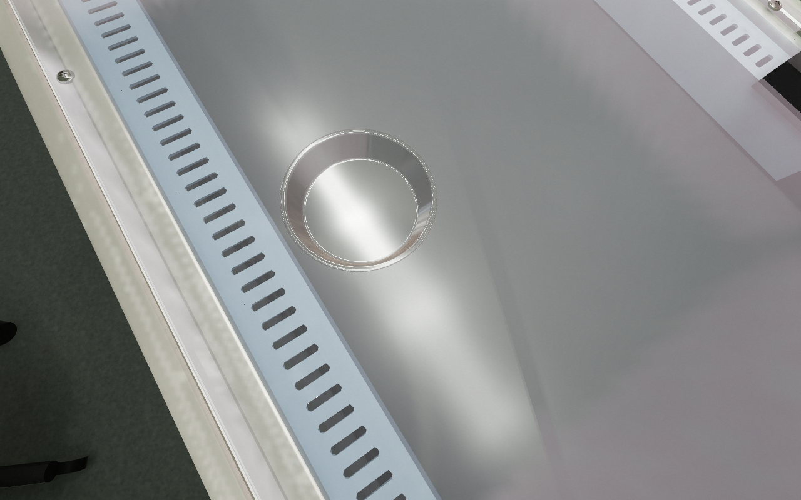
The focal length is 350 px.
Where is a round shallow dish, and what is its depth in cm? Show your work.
Position in the image: (326, 212)
Endpoints: (279, 200), (437, 200)
Size in pixels = 437 - 279 = 158 px
Actual size ≈ 7.5 cm
Distance = focal length · actual size / size in pixels = 350 · 7.5 / 158 = 16.6 cm
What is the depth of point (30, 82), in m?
0.195
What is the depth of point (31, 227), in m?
0.928
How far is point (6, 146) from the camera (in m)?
0.989
